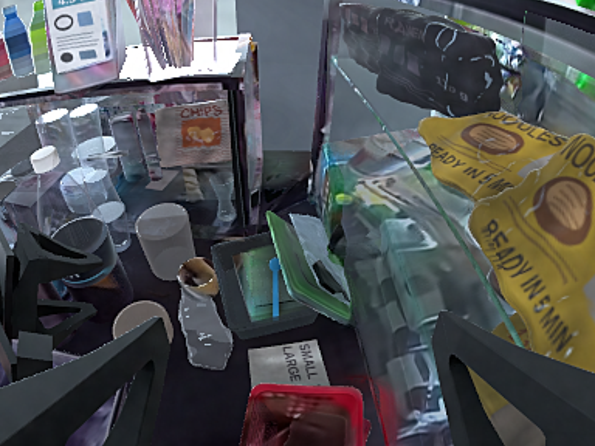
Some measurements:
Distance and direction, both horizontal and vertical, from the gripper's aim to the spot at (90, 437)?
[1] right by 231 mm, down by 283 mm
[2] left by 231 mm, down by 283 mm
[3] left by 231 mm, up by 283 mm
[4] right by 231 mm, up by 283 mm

[2] left by 231 mm, down by 283 mm

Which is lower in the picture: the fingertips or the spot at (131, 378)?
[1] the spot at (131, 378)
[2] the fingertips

[1] the spot at (131, 378)

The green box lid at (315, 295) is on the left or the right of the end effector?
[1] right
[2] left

[1] right

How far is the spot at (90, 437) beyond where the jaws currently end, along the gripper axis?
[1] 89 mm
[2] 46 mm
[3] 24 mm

[1] 89 mm

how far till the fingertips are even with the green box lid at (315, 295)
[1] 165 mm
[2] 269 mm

[2] 269 mm

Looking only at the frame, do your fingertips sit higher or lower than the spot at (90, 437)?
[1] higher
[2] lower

[1] higher

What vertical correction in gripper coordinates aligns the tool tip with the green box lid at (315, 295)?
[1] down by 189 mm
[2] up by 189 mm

[1] down by 189 mm

